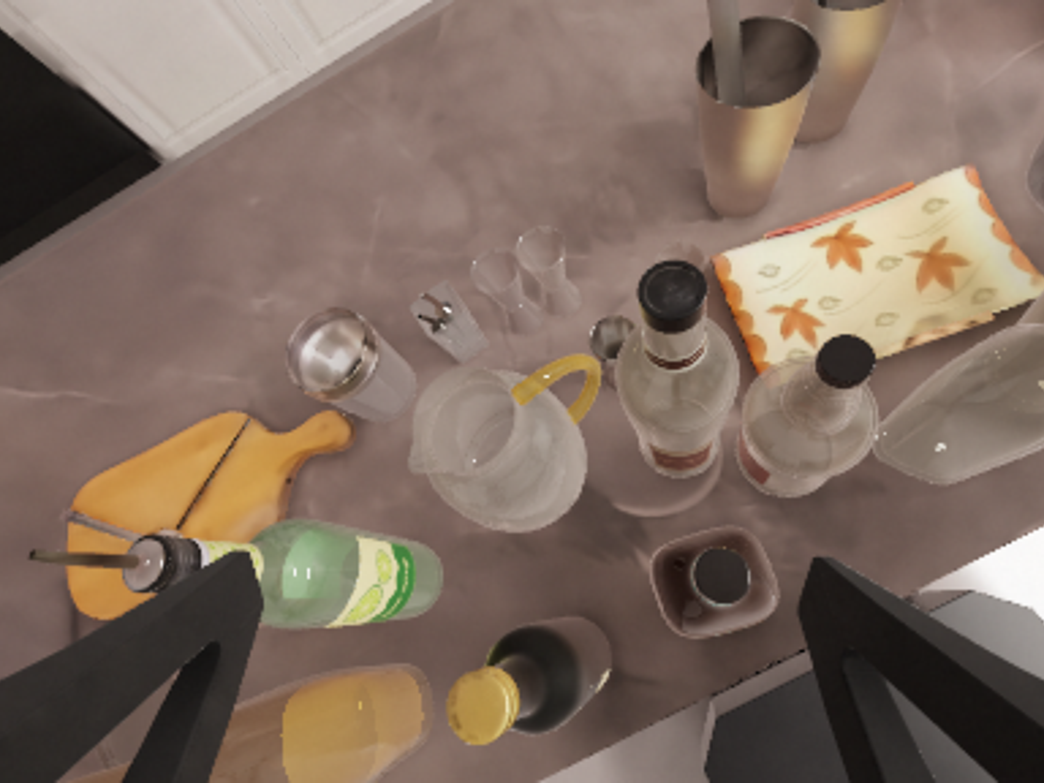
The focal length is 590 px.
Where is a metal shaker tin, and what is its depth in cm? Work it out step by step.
Location: (792, 58)
Edge pixels: (758, 16), (758, 211)
Apparent span = 211 − 16 = 195 px
Actual span ≈ 17.3 cm
Depth = focal length × actual span ÷ apparent span = 590 × 17.3 ÷ 195 = 52.3 cm
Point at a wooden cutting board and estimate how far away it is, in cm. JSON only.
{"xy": [259, 490], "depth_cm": 64.1}
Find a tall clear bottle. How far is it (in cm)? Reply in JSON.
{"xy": [996, 414], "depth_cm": 34.7}
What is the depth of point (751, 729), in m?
1.013
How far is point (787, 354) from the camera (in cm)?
54.2
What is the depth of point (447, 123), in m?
0.759
